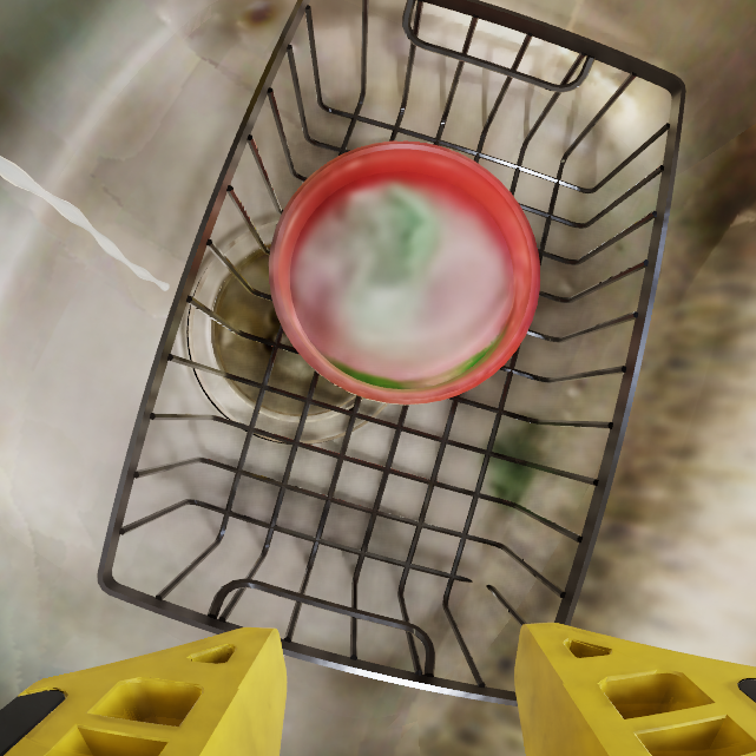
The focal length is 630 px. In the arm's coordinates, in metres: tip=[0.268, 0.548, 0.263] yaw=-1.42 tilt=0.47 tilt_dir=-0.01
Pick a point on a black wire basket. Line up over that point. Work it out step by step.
Black wire basket: at (616, 445)
Where the gripper would land: (364, 499)
Error right in the picture ≈ 0.088 m
Error up in the picture ≈ 0.026 m
Picture right, in the arm's axes = (cos(yaw), sin(yaw)) = (cos(-1.42), sin(-1.42)) = (0.150, -0.989)
Picture up, in the arm's axes = (-sin(yaw), cos(yaw)) = (0.989, 0.150)
Move = error right * picture right + error up * picture up = 0.088 * (0.150, -0.989) + 0.026 * (0.989, 0.150) = (0.039, -0.083) m
Goal = tip + move = (0.268, 0.548) + (0.039, -0.083) = (0.307, 0.465) m
Length of the move = sqrt(0.039^2 + (-0.083)^2) = 0.092 m
Lined up to begin with (within 0.02 m)? 0.092 >= 0.02, so no
